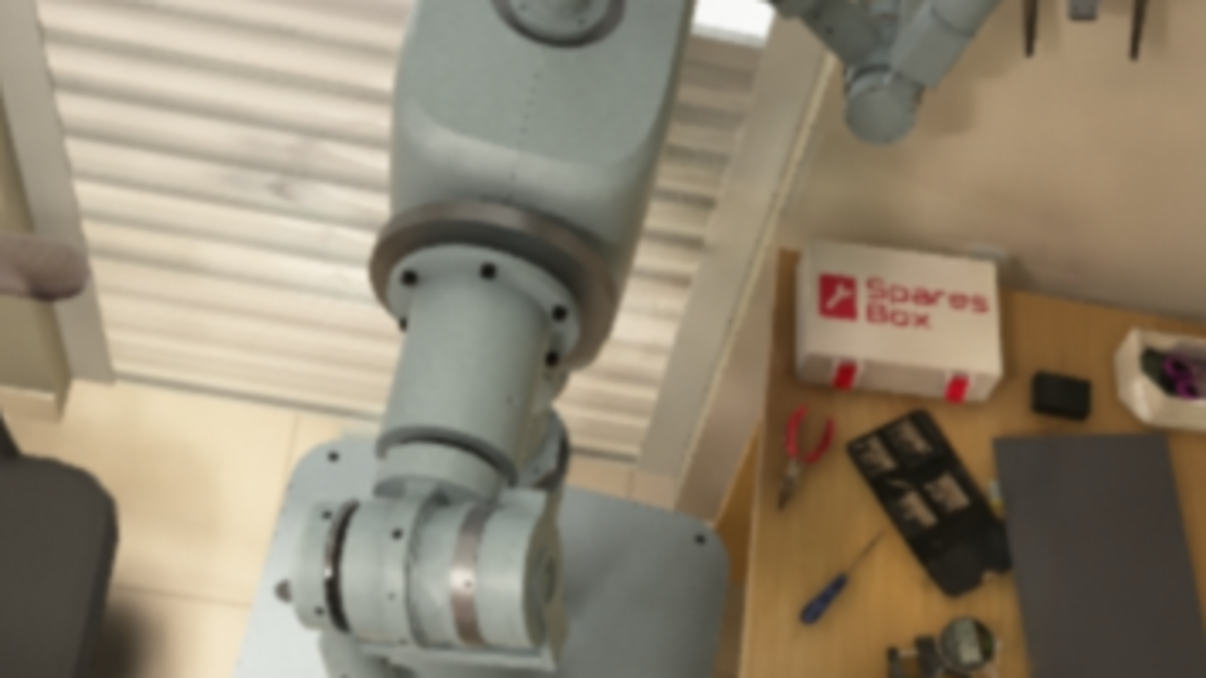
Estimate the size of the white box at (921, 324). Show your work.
True size ~ 21.5 cm
Opposite edges: (796, 310), (998, 334)
Size in the image = sqrt((998 - 796)**2 + (334 - 310)**2) = 203 px
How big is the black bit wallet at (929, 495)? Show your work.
True size ~ 20.0 cm
Opposite edges: (884, 427), (987, 582)
Size in the image = sqrt((987 - 884)**2 + (582 - 427)**2) = 186 px
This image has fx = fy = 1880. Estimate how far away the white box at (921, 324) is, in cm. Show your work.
Depth = focal length * true size / size in the image = 1880 * 21.5 / 203 = 199.1 cm
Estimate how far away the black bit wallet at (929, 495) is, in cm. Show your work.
Depth = focal length * true size / size in the image = 1880 * 20.0 / 186 = 202.2 cm
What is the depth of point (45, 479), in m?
2.116
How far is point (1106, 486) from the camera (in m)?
1.981
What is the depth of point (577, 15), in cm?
123.9
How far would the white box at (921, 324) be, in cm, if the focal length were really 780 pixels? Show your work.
Depth = focal length * true size / size in the image = 780 * 21.5 / 203 = 82.6 cm
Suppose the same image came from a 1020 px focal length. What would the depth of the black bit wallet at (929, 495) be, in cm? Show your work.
Depth = focal length * true size / size in the image = 1020 * 20.0 / 186 = 109.7 cm
